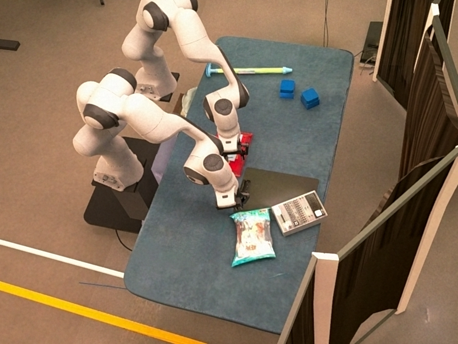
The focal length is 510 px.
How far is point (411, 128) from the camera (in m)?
1.89
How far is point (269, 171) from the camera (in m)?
2.19
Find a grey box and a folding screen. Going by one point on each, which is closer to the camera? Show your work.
Grey box: at (287, 219), depth ≈ 201.7 cm
Folding screen: at (351, 287), depth ≈ 153.6 cm
Depths: 153.6 < 201.7
Answer: folding screen
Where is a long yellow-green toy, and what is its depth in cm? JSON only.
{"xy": [285, 69], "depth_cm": 243.0}
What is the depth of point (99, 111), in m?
1.61
